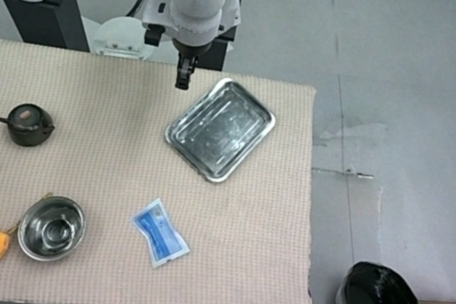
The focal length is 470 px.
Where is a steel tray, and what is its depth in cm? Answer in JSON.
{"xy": [214, 131], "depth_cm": 124.3}
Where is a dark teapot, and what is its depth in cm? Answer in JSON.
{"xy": [42, 132], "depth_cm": 112.2}
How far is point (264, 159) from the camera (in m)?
1.234
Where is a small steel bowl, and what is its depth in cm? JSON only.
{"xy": [48, 221], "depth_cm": 107.1}
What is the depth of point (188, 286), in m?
1.065
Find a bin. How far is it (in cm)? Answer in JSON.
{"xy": [360, 297], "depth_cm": 182.2}
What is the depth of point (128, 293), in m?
1.037
